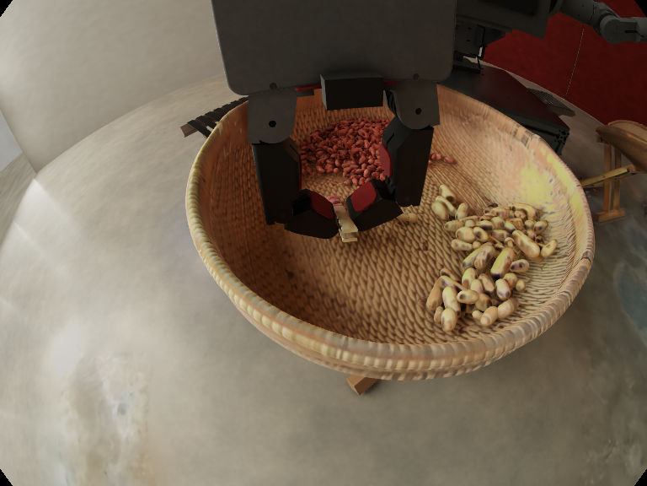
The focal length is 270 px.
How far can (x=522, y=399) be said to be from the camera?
0.445 metres

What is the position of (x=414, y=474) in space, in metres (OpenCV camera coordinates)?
(0.185, 0.467, 0.387)

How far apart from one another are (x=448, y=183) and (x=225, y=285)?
363mm

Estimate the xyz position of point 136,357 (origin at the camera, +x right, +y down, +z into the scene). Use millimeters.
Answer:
(-508, 310, 569)

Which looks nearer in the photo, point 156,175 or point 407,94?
point 407,94

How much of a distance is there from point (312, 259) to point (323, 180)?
14.9 cm

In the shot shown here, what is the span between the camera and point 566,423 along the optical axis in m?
0.371

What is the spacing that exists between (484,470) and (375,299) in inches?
20.40

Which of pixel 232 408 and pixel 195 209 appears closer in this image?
pixel 195 209

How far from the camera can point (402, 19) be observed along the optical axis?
142 millimetres

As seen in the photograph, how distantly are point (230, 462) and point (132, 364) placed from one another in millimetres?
371

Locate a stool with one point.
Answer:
[585,183]

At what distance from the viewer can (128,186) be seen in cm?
108.4

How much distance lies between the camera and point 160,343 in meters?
0.598

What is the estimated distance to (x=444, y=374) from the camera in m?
0.157

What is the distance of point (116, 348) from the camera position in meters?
0.581

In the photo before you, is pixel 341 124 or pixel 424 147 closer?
pixel 424 147

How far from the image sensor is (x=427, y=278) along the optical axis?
0.293 metres
